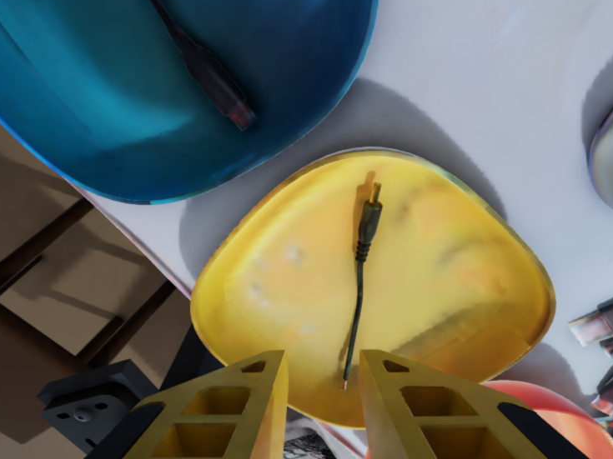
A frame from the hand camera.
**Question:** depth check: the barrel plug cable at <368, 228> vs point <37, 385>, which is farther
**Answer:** point <37, 385>

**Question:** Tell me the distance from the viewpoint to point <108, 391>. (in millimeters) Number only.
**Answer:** 227

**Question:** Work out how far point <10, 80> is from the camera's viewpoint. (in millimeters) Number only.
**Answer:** 127

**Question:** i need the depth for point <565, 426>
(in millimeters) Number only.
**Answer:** 218

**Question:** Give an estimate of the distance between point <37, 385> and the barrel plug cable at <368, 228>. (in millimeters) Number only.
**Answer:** 663

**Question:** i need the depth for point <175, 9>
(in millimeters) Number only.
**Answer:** 127

